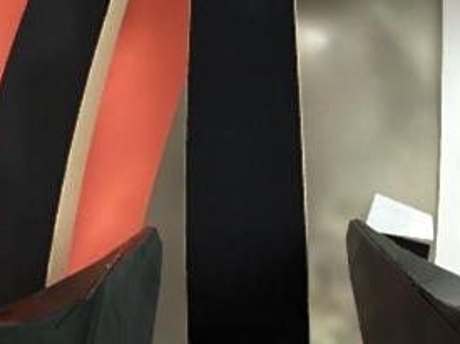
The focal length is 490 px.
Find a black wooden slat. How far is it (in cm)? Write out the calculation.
Position in the image: (255, 328)
Edges: (184, 165), (304, 161)
Apparent size = sqrt((304 - 184)^2 + (165 - 161)^2) = 120 px
Physical size: about 4.0 cm
Distance from the camera = focal length * physical size / apparent size = 490 * 4.0 / 120 = 16.3 cm
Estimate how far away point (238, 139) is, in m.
0.161
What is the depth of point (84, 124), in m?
0.169
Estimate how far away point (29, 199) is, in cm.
15.8
